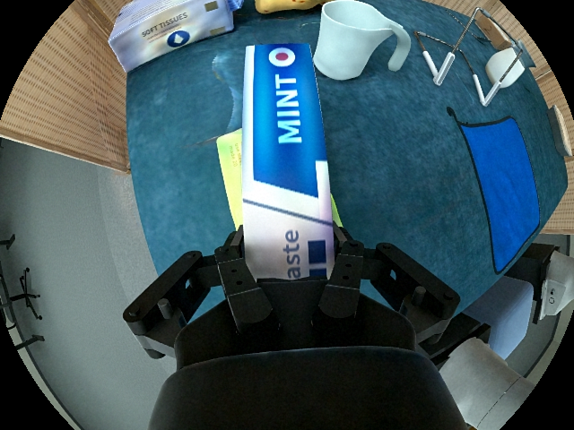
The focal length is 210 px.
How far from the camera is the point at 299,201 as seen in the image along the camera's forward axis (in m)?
0.122

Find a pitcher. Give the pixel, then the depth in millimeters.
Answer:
[345, 26], 147 millimeters

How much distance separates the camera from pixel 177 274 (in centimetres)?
8.6

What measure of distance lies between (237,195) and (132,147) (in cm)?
22.0

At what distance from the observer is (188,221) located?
0.244m

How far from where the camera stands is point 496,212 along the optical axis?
245 mm

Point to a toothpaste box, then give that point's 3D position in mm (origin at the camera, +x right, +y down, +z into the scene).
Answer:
(273, 132), at (-8, -52, 122)

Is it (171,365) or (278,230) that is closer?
(278,230)

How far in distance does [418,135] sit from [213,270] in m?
0.309

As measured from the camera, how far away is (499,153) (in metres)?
0.247

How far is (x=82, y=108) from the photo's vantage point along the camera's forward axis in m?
0.434

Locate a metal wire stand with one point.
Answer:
(489, 98)

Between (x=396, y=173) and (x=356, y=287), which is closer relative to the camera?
(x=356, y=287)

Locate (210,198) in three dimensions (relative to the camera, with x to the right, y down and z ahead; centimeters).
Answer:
(-9.4, -2.0, 24.4)

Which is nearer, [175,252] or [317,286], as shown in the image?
[317,286]

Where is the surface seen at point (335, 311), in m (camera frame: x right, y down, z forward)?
(0.014, 0.029, 0.056)

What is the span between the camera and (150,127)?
24.5cm

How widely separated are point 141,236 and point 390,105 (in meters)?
1.270

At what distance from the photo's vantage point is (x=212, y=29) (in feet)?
0.752

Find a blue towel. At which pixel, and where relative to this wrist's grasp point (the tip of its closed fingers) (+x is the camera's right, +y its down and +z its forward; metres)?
[520,194], offset (0.517, -0.060, 0.094)

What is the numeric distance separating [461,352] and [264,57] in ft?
1.604
